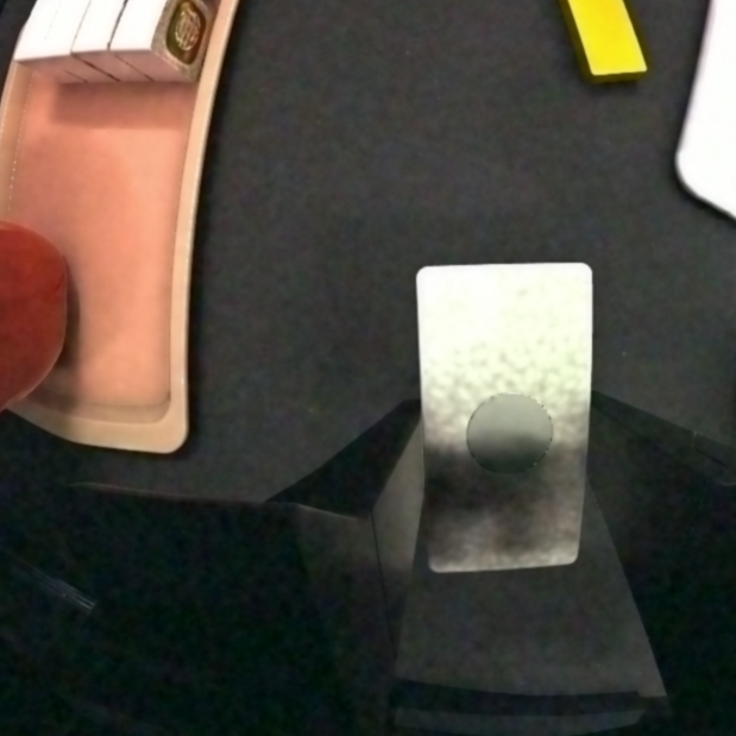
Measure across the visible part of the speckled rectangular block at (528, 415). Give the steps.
Physical span ≈ 3.6 cm
Edge pixels: (422, 419), (589, 414)
Span in pixels = sqrt((589 - 422)^2 + (419 - 414)^2) = 167 px
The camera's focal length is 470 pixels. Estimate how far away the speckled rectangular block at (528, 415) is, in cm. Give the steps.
Distance from the camera = focal length * physical span / span in pixels = 470 * 3.6 / 167 = 10.1 cm
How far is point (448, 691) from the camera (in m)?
0.202
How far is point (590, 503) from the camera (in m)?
0.186
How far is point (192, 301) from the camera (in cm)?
17.9
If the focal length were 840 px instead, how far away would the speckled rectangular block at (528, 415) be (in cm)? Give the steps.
Distance from the camera = focal length * physical span / span in pixels = 840 * 3.6 / 167 = 18.1 cm
